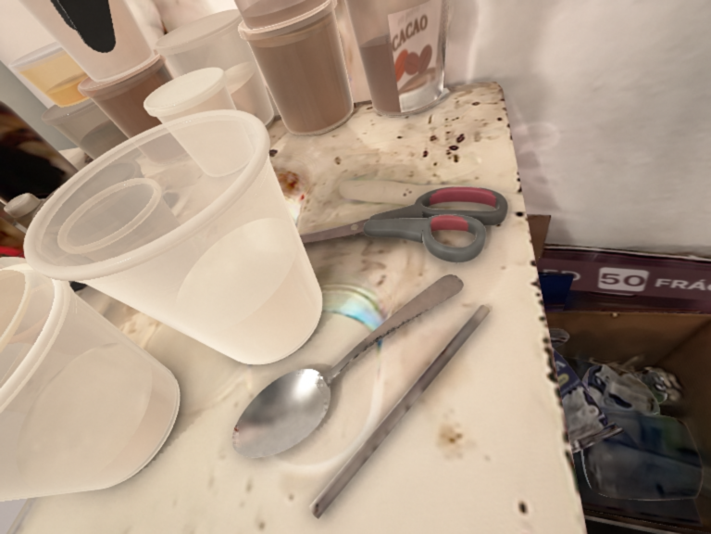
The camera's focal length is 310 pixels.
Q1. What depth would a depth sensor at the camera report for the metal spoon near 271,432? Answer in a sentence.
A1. That's 0.181m.

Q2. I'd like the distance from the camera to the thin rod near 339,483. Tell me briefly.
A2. Roughly 0.156m from the viewpoint.

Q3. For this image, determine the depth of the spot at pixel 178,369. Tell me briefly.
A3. About 0.229m.

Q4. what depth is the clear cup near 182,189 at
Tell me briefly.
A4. 0.197m, roughly.

